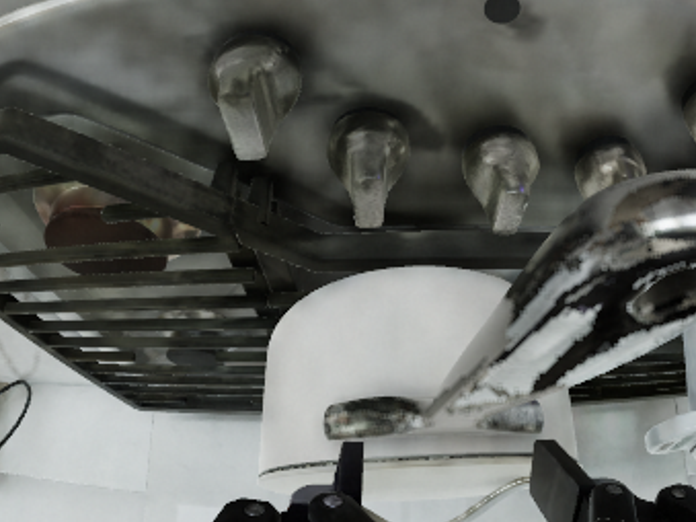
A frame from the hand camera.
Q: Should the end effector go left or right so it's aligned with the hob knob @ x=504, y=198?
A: right
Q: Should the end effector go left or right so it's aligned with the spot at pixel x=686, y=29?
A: right
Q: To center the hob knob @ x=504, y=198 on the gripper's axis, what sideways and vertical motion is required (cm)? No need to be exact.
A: 4 centimetres to the right, then 9 centimetres up
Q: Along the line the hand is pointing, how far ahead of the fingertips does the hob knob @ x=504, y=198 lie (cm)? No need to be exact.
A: 7 centimetres
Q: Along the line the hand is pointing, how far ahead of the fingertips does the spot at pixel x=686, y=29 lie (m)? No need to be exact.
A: 0.03 metres
